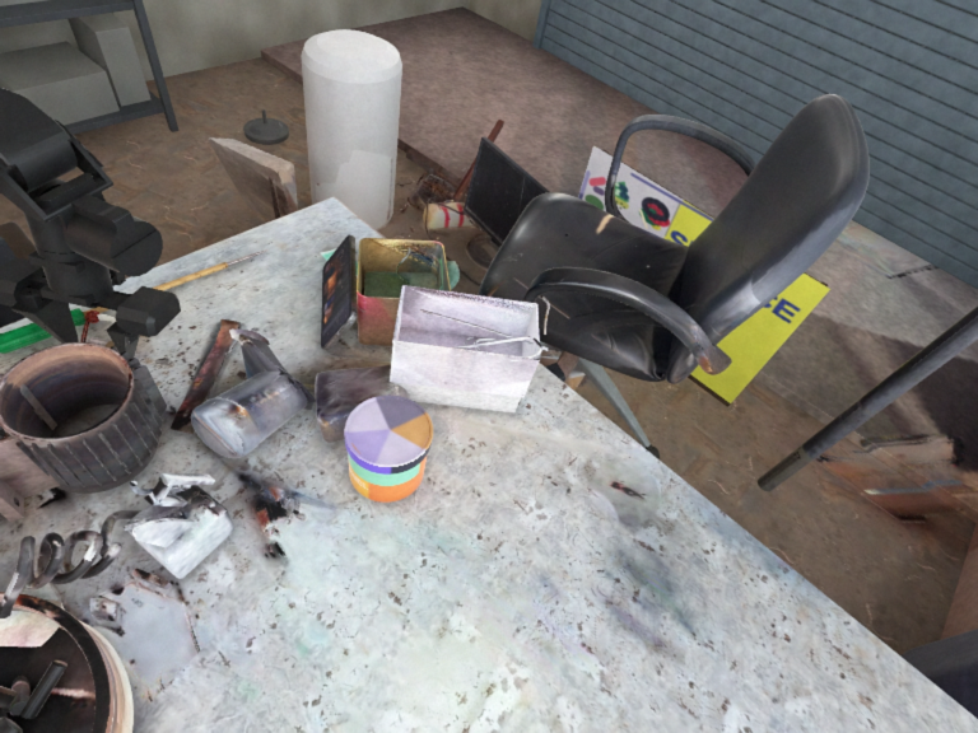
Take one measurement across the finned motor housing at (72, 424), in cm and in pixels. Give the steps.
Actual size ≈ 16.0 cm
Edges: (47, 347), (94, 492)
Apparent size = sqrt((94 - 47)^2 + (492 - 347)^2) = 152 px
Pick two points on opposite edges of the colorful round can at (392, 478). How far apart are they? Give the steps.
Actual size ≈ 8.1 cm
Edges: (350, 477), (421, 480)
Apparent size = sqrt((421 - 350)^2 + (480 - 477)^2) = 71 px
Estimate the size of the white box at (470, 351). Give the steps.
Actual size ≈ 17.6 cm
Edges: (392, 340), (539, 361)
Apparent size = sqrt((539 - 392)^2 + (361 - 340)^2) = 148 px
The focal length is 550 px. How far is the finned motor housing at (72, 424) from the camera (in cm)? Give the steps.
Depth = focal length * actual size / apparent size = 550 * 16.0 / 152 = 57.9 cm
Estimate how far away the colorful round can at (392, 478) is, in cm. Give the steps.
Depth = focal length * actual size / apparent size = 550 * 8.1 / 71 = 62.7 cm
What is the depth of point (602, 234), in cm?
158.4
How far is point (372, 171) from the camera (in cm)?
200.5
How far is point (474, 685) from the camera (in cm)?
54.3
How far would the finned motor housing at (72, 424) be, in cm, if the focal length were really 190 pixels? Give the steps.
Depth = focal length * actual size / apparent size = 190 * 16.0 / 152 = 20.0 cm
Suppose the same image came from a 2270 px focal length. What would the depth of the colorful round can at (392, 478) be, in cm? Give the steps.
Depth = focal length * actual size / apparent size = 2270 * 8.1 / 71 = 259.0 cm
